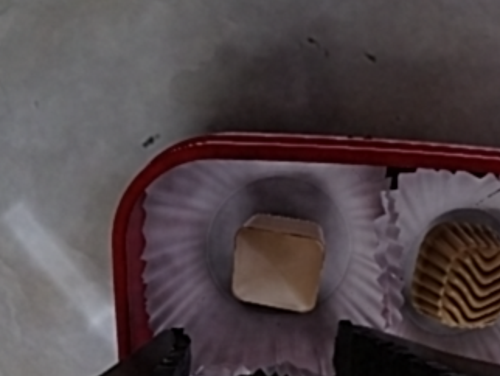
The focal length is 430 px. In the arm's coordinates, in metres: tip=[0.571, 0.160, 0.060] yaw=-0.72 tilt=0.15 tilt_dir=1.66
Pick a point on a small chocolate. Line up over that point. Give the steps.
Small chocolate: pixel (274, 247)
Spot straight below the gripper: (261, 296)
Offset right in the image ~ 0.003 m
Offset up in the image ~ 0.015 m
Image right, in the arm's axes = (cos(yaw), sin(yaw)) = (cos(-0.72), sin(-0.72)) = (0.752, -0.659)
Image up, in the arm's axes = (-sin(yaw), cos(yaw)) = (0.659, 0.752)
Move = offset right * image right + offset up * image up = 0.003 * (0.752, -0.659) + 0.015 * (0.659, 0.752) = (0.012, 0.009) m
Goal = tip + move = (0.571, 0.160) + (0.012, 0.009) = (0.583, 0.169) m
Length of the move = sqrt(0.012**2 + 0.009**2) = 0.015 m
Lined up already (within 0.02 m)? 0.015 < 0.02, so yes
